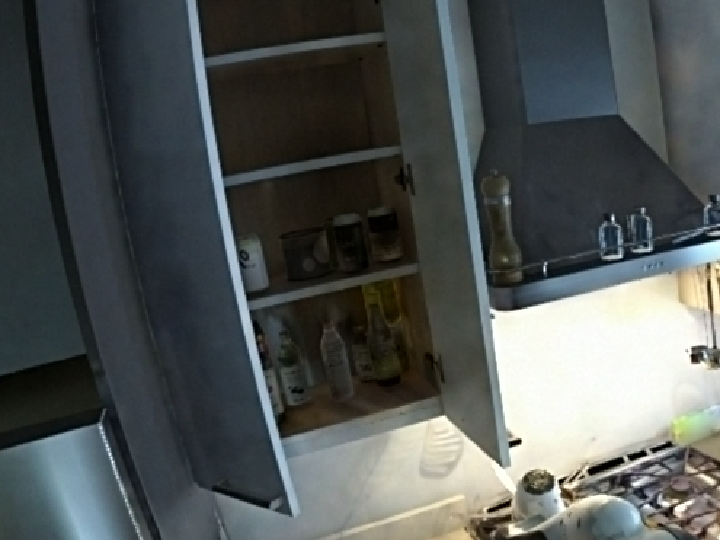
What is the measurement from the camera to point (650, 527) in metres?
0.900

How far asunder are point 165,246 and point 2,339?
351 mm

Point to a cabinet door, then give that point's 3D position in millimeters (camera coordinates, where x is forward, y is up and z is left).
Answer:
[153,99], at (1132, 294, 365)

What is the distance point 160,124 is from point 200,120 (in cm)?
11.4

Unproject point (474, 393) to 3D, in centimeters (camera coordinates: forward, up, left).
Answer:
(127.0, -23.6, -21.7)

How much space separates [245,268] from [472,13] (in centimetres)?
87.7

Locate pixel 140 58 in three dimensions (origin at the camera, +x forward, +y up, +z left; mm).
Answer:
(1133, 370, 397)

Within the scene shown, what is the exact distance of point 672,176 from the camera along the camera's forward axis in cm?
152.4

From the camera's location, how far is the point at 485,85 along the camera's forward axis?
1.689 m

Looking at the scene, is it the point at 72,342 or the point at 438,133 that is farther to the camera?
the point at 438,133

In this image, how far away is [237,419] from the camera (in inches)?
47.50

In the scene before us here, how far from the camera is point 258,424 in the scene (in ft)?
3.837

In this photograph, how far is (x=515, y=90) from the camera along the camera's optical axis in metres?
1.529

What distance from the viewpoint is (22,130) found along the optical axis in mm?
930

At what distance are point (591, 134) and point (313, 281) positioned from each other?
0.739 meters

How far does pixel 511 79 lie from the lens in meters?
1.538
